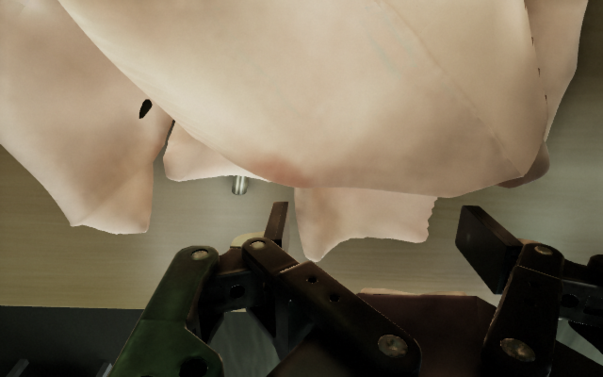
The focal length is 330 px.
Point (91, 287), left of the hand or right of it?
left
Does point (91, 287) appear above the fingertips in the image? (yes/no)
no
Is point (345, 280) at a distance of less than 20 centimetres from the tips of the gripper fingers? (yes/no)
yes
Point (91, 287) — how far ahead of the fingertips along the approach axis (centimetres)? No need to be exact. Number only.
5
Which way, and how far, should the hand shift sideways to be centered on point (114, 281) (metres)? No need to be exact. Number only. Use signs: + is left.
0.17
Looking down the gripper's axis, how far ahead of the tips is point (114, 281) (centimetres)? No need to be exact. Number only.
5
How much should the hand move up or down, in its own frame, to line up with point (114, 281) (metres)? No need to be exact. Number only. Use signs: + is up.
-0.08
